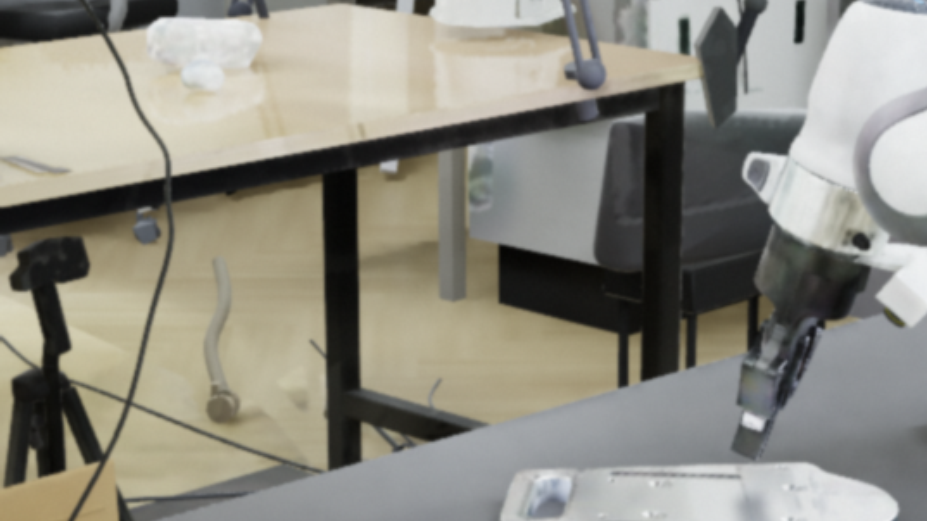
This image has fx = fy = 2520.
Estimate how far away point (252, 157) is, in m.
2.870
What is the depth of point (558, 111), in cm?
329.7
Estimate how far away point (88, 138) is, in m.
2.872
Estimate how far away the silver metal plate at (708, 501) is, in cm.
177.1
